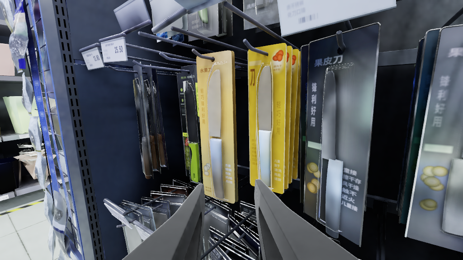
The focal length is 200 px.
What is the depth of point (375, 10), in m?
0.148
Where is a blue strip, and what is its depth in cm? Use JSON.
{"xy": [55, 143], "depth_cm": 54.7}
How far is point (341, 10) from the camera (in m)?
0.159
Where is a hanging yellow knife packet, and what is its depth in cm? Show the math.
Position in the image: (220, 164)
Opposite edges: (213, 52), (217, 199)
Span in the image = √((217 − 213)² + (199 − 52)²) = 147 px
Real span ≈ 26.6 cm
Depth = focal length × real span / span in the image = 200 × 26.6 / 147 = 36.2 cm
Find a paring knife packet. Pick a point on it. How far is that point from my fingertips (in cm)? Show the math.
Where the fingertips would meet: at (229, 190), depth ≈ 11.4 cm
Paring knife packet: at (338, 129), depth ≈ 23.7 cm
Ahead = object depth − fingertip depth = 23.7 − 11.4 = 12.3 cm
Right of the fingertips ≈ 13.1 cm
Down from the fingertips ≈ -3.5 cm
Total distance = √(ahead² + right² + down²) = √(12.3² + 13.1² + (-3.5)²) = 18.3 cm
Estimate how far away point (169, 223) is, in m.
0.072
